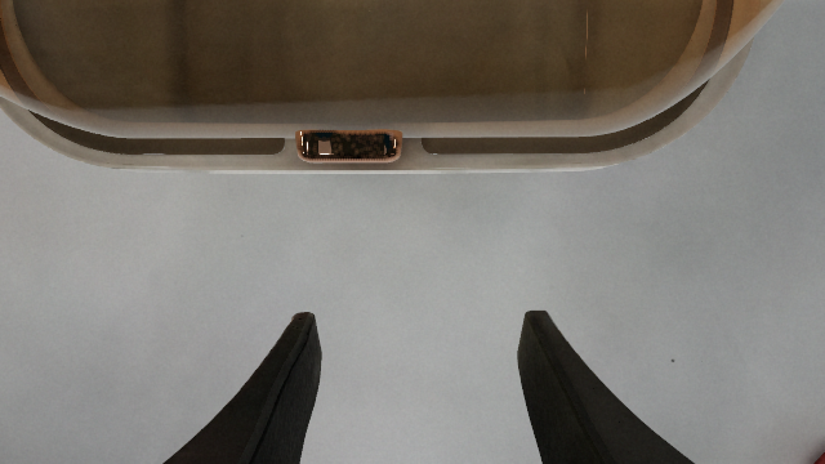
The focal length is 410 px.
From the hand's current position, point (814, 16) is to the right.
The forward offset of point (814, 16) from the gripper's fingertips along the approach axis is 10 inches.
From the end effector fingertips to point (219, 175) it is 10 inches.
Only counting the approach direction, point (776, 72) is forward of the fingertip plane by 9 inches.
In the photo, point (776, 72) is found to the right of the gripper.
